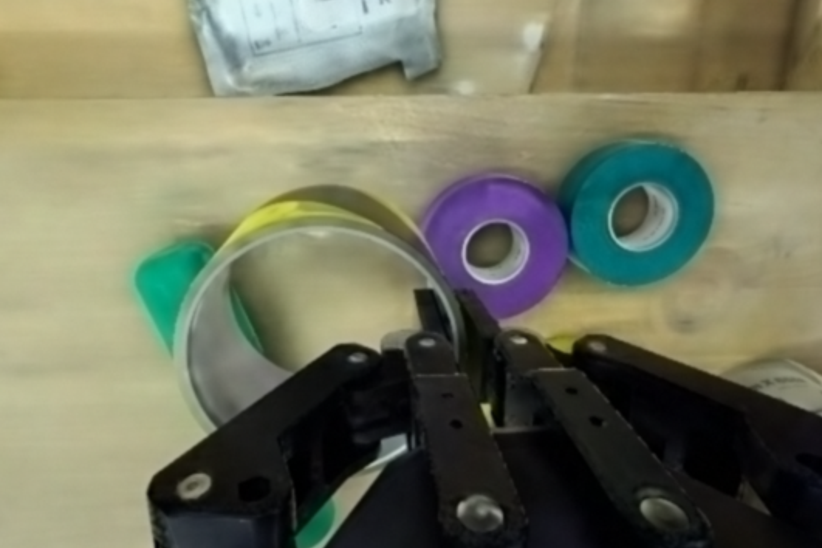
Input: Determine whether the teal tape roll seen at (683, 229) is narrower than 10 cm.
A: No
B: Yes
Output: B
Input: Which is the closer of the two, the silver bag or the tape roll seen at (203, 327)?
A: the silver bag
B: the tape roll
Output: B
Input: Give the depth of the teal tape roll seen at (683, 229) relative to the camera.
A: 14.3 cm
B: 8.5 cm
C: 24.1 cm
Output: C
